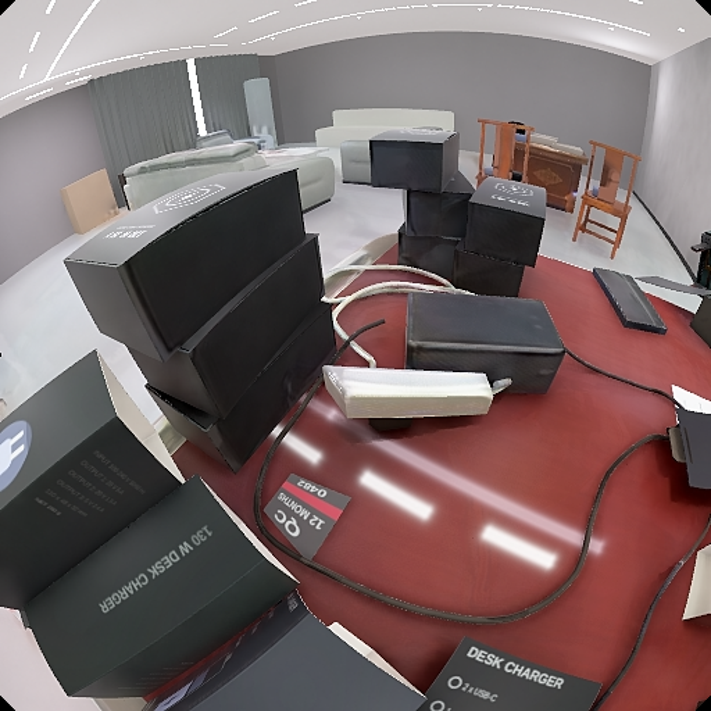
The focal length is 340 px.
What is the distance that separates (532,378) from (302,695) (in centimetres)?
32.9

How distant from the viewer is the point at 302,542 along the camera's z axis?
9.44 inches

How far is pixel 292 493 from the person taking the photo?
0.894 ft

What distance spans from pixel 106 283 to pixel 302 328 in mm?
190

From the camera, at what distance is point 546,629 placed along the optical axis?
0.546ft

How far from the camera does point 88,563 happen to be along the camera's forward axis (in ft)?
0.46

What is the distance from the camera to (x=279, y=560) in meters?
0.23

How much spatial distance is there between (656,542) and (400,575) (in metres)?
0.24

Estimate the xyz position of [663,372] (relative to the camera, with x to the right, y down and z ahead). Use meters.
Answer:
(0.429, 0.024, 0.335)

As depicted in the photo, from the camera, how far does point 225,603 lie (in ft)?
0.49

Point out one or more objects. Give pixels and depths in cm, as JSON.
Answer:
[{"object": "printed black box", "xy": [92, 490], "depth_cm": 12.9}, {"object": "flat grey slab", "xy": [626, 289], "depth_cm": 45.9}]

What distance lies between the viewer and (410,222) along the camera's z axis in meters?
0.46

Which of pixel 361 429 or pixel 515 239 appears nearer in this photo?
pixel 361 429

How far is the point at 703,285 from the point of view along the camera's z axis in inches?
18.24

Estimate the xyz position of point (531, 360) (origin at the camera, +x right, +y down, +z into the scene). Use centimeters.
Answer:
(17.2, 0.5, 30.1)

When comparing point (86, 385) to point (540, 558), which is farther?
point (540, 558)

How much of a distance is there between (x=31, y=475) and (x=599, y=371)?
0.52 meters

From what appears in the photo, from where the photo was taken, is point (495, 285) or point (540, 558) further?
point (495, 285)
